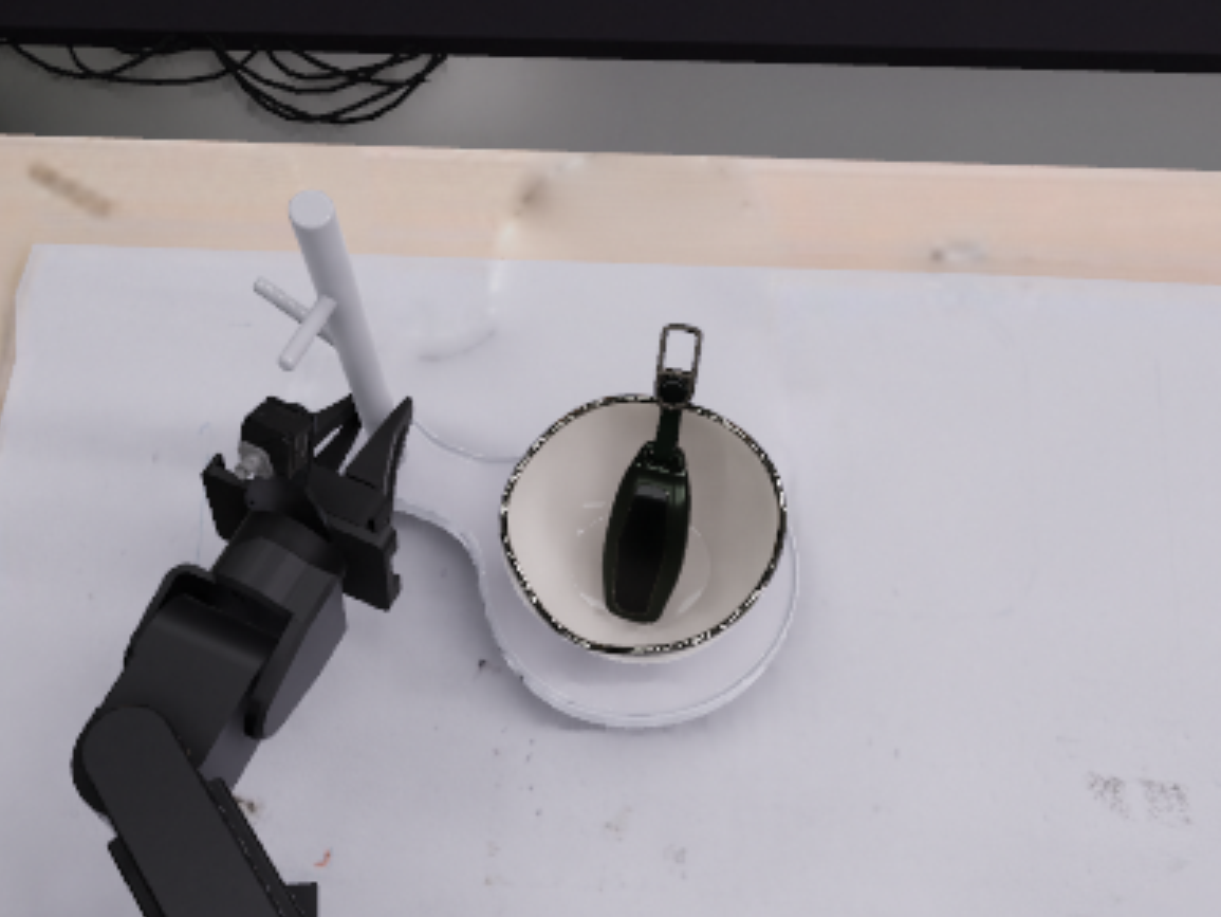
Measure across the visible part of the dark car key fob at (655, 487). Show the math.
True size ≈ 15.6 cm
Edge pixels: (629, 621), (689, 323)
Size in pixels = sqrt((689 - 629)^2 + (621 - 323)^2) = 304 px
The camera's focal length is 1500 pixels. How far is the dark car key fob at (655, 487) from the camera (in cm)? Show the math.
Depth = focal length * true size / size in pixels = 1500 * 15.6 / 304 = 77.0 cm
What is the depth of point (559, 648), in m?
0.788
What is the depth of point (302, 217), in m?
0.597
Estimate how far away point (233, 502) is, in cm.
74.2
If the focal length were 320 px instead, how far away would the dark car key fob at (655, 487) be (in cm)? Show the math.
Depth = focal length * true size / size in pixels = 320 * 15.6 / 304 = 16.4 cm
